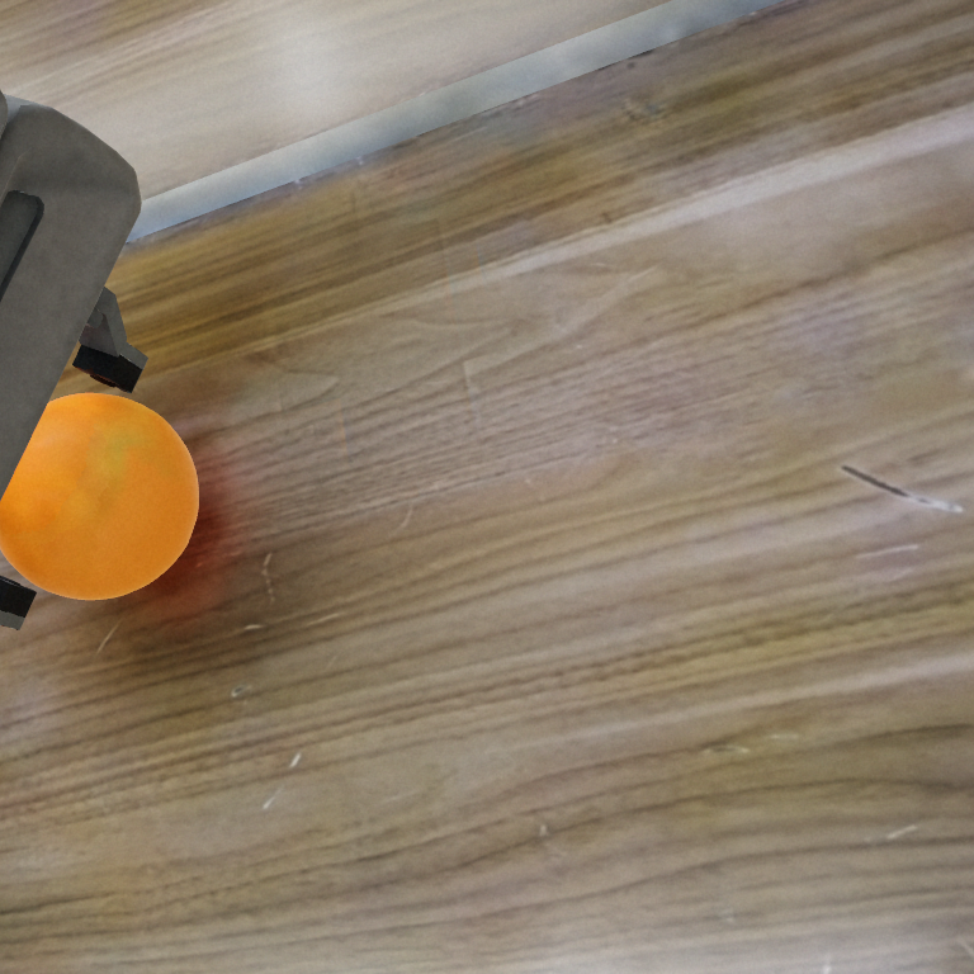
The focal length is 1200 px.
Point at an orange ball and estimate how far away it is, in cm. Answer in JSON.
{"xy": [109, 455], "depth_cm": 41.5}
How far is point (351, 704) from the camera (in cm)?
43.0
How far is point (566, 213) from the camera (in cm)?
45.4
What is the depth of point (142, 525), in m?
0.420
